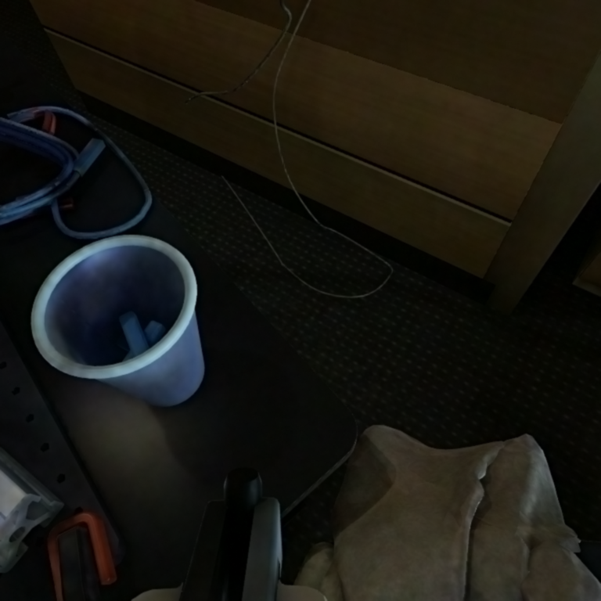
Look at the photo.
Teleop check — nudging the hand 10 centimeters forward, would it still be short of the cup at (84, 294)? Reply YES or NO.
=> YES
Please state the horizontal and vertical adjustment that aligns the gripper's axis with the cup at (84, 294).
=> left by 11.4 centimeters, up by 2.6 centimeters
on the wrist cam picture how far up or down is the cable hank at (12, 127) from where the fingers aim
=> up by 13.3 centimeters
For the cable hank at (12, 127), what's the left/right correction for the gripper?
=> left by 24.1 centimeters
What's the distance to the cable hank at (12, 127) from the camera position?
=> 41.8 centimeters
